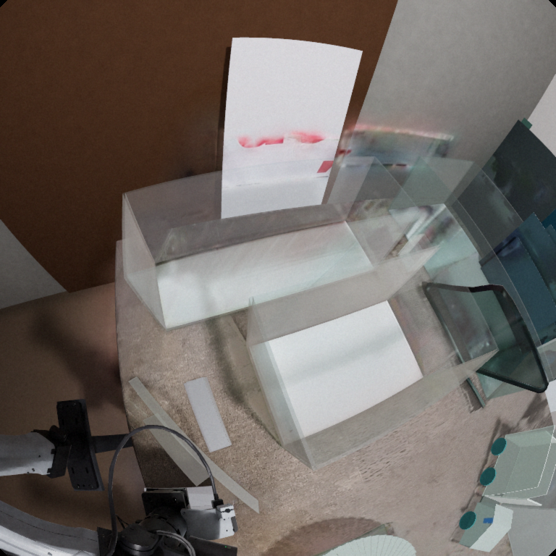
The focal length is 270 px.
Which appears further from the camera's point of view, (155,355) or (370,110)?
(370,110)

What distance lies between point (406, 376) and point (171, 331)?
549mm

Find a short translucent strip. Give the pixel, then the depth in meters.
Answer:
[167, 441], 0.425 meters

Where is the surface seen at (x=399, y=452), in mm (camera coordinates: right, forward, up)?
(272, 465, -389)

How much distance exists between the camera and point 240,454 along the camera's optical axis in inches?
17.33

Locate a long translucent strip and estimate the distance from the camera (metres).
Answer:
(224, 479), 0.403 metres

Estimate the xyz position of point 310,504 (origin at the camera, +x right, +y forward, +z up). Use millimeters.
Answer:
(65, 398, -455)

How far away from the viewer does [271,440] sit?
46.2 cm

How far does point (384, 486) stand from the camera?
424 mm

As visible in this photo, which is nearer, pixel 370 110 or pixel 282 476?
pixel 282 476

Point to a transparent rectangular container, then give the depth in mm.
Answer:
[417,347], 564 mm

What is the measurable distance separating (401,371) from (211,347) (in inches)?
17.23

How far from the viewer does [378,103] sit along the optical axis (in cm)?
91.1

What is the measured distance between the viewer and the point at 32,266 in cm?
101.6

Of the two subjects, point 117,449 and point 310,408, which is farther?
point 310,408

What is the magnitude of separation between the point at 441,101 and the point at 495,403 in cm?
129.6

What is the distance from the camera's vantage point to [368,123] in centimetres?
100.0

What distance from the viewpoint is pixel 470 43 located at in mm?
625

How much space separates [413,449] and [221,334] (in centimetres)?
51.6

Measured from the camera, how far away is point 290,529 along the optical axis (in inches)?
14.38
